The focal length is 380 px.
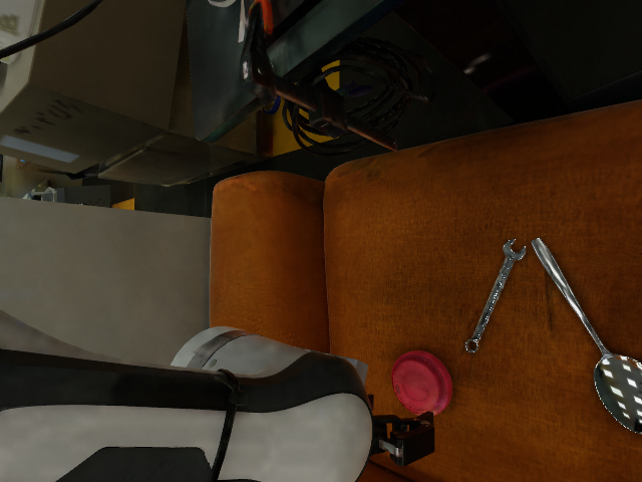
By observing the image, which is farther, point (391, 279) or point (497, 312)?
point (391, 279)

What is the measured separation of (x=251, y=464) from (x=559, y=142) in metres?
0.521

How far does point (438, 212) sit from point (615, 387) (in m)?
0.301

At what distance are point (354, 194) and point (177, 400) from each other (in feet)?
1.874

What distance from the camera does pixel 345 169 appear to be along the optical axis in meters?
0.767

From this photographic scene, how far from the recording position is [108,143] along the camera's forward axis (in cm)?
127.6

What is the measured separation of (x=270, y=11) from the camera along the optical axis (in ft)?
1.207

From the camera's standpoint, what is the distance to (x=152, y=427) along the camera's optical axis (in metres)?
0.173

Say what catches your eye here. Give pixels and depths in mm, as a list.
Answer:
- spoon [626,405]: 422 mm
- wrench [502,278]: 514 mm
- coiled cable [391,71]: 407 mm

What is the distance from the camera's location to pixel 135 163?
1.539 meters

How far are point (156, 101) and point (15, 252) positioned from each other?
68.0 centimetres

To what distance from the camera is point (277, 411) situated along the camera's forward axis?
0.695 feet

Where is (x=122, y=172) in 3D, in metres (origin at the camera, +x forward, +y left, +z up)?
(1.661, 0.862, 0.299)

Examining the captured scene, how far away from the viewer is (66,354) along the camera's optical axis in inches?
6.65

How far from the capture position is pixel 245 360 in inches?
10.60

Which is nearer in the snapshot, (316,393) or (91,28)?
(316,393)

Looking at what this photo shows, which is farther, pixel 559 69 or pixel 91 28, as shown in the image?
pixel 91 28

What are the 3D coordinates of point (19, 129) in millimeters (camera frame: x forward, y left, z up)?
(1203, 951, 353)
